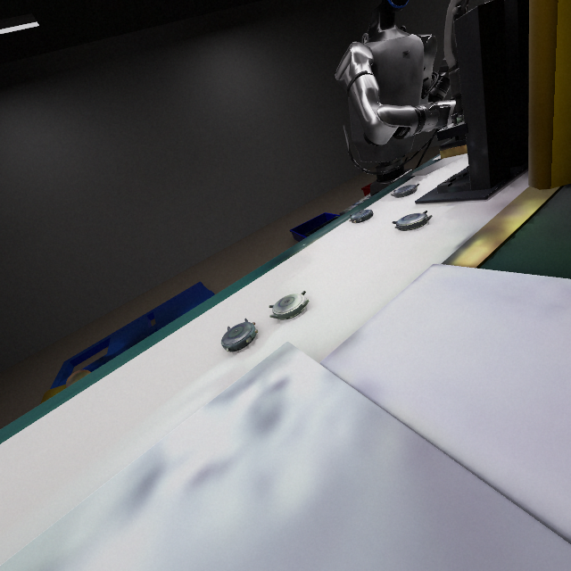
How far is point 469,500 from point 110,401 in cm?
41.1

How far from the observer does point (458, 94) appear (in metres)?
0.419

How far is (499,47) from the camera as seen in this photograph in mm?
371

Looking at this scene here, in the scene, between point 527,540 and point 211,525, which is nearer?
point 527,540

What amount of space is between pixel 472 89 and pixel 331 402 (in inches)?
19.08

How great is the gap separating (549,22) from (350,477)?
51.1 cm

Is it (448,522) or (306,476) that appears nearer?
(448,522)

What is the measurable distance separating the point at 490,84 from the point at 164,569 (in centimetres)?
62.0

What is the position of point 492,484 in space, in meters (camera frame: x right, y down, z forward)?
(0.104, 0.100, 0.132)

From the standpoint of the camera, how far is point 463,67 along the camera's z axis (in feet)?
1.248

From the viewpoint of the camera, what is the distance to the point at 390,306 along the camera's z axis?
0.917 feet

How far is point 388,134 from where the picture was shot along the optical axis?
0.604 meters

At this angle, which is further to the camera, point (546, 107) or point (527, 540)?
point (546, 107)

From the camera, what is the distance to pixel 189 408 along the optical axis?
285 millimetres

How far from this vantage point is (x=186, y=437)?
218 millimetres

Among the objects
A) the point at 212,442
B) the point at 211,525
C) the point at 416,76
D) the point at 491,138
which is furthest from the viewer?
the point at 416,76

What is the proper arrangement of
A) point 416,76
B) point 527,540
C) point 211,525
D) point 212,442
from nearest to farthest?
point 527,540
point 211,525
point 212,442
point 416,76

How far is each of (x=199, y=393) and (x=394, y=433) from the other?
0.721ft

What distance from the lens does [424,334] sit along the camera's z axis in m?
0.229

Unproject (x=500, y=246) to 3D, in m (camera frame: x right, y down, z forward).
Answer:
(0.256, -0.046, 0.313)

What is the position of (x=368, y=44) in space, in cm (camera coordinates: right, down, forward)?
(20.7, -60.0, 65.3)

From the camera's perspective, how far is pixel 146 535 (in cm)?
16.3

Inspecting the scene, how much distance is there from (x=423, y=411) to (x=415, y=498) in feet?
0.191
